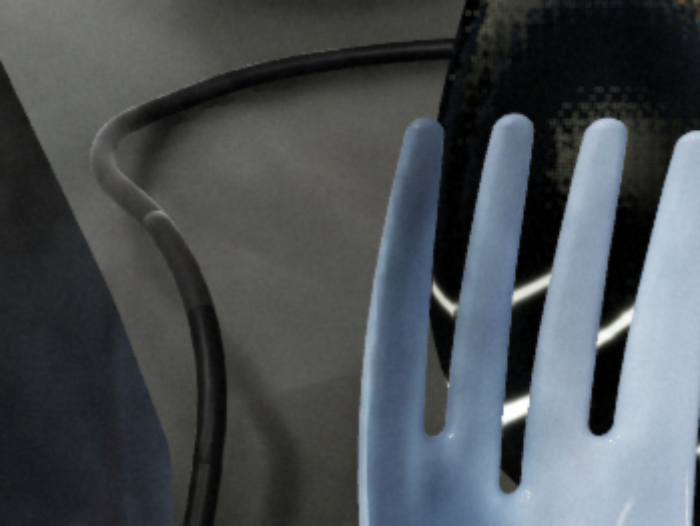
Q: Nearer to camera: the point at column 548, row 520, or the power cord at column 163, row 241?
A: the point at column 548, row 520
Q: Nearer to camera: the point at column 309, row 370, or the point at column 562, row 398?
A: the point at column 562, row 398
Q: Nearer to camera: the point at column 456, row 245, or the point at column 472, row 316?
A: the point at column 472, row 316
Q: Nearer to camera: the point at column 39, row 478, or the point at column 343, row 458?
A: the point at column 39, row 478
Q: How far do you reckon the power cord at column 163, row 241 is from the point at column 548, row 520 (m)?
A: 0.262 m
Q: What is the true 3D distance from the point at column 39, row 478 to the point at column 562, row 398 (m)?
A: 0.078 m
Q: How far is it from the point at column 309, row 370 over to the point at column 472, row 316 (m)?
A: 0.295 m
